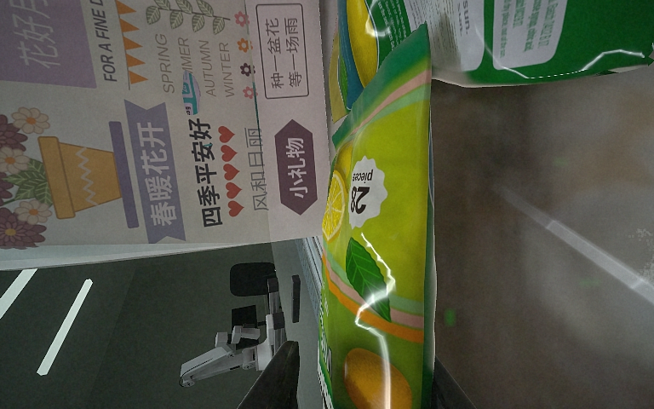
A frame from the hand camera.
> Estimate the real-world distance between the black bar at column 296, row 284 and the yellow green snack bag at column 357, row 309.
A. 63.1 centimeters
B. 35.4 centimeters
B
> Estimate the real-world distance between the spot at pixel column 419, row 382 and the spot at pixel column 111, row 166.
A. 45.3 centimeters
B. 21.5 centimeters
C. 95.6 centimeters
B
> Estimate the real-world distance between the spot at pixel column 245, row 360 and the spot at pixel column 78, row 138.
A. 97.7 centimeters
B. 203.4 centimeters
A
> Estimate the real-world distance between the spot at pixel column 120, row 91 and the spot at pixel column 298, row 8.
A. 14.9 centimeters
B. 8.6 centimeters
A
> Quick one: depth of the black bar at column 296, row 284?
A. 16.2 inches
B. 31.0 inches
A
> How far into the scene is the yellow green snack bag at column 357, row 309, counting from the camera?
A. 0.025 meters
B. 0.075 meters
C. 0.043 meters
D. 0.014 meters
B
